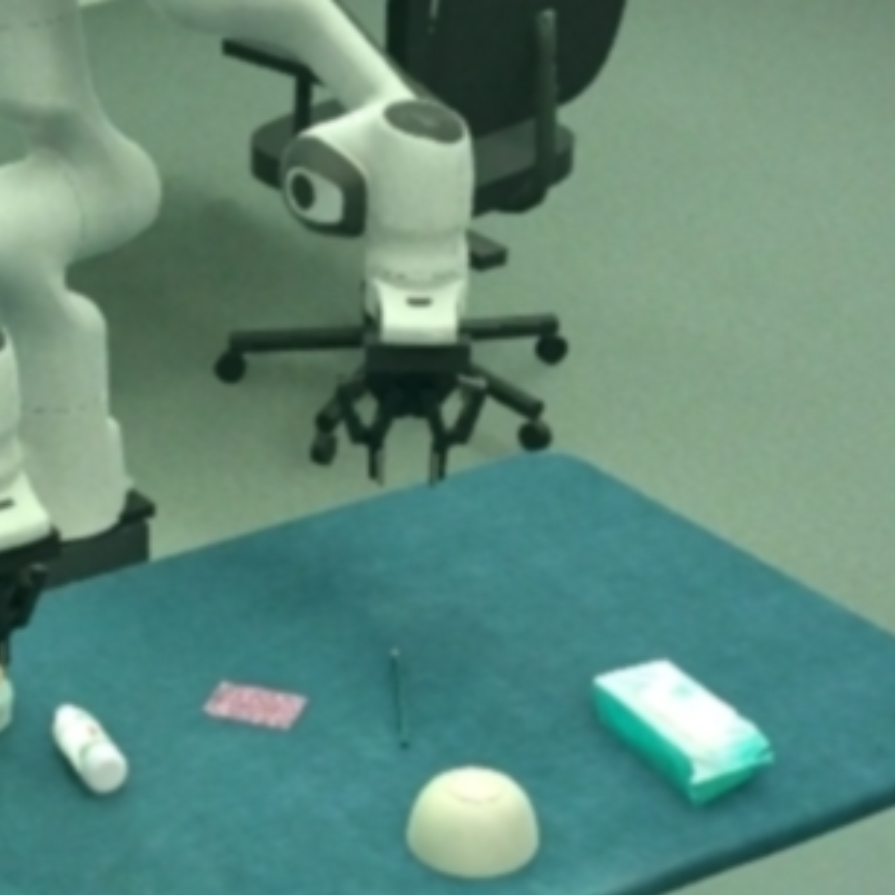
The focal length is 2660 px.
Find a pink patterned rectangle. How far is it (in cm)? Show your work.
Position in the image: (226, 703)
Edge pixels: (210, 697), (300, 713)
Apparent size = sqrt((300 - 210)^2 + (713 - 697)^2) = 91 px
Real size: about 8.7 cm
Depth = focal length * real size / apparent size = 2660 * 8.7 / 91 = 254.3 cm
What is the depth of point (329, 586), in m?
2.680
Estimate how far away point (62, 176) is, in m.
2.594
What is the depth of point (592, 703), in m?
2.485
